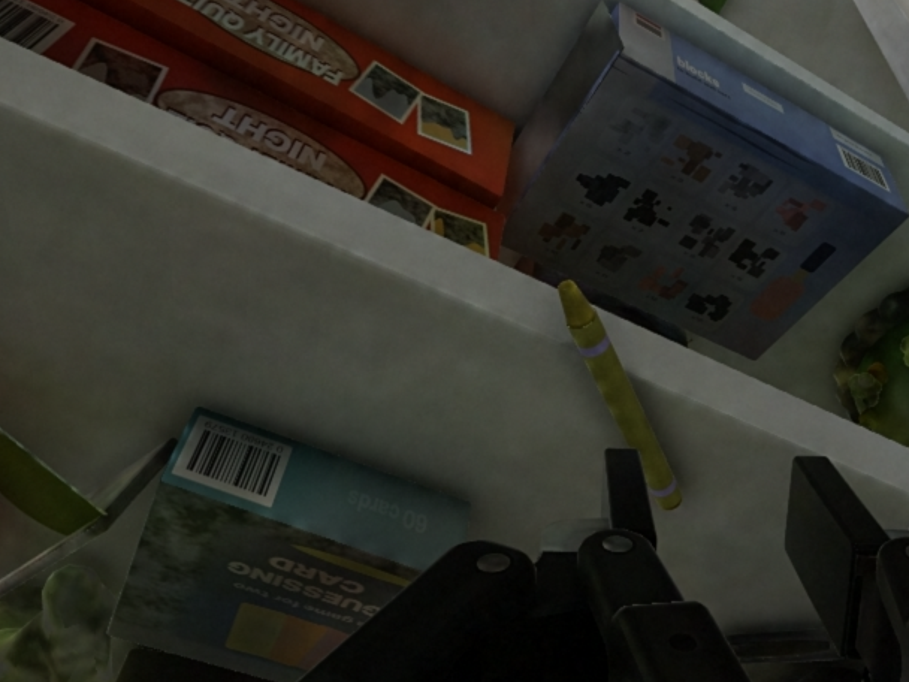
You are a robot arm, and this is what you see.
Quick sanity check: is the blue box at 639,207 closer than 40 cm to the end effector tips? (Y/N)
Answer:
Y
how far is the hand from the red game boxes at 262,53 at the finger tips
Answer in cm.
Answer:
33.1 cm
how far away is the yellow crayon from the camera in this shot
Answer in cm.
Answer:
20.0 cm
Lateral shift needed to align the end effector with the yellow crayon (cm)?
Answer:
left 2.3 cm
